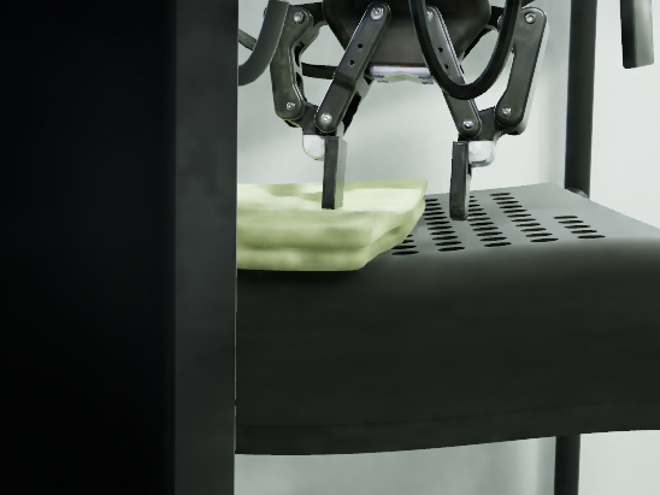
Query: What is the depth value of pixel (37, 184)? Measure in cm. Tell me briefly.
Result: It's 49.7 cm away.
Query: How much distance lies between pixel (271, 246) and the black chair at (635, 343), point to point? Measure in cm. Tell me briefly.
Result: It's about 16.7 cm.
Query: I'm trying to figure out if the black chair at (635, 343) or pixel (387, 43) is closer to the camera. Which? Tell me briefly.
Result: Going with the black chair at (635, 343).
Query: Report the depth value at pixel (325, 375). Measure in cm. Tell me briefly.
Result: Roughly 70.9 cm from the viewpoint.
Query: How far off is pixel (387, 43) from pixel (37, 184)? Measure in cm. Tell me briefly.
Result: approx 34.8 cm
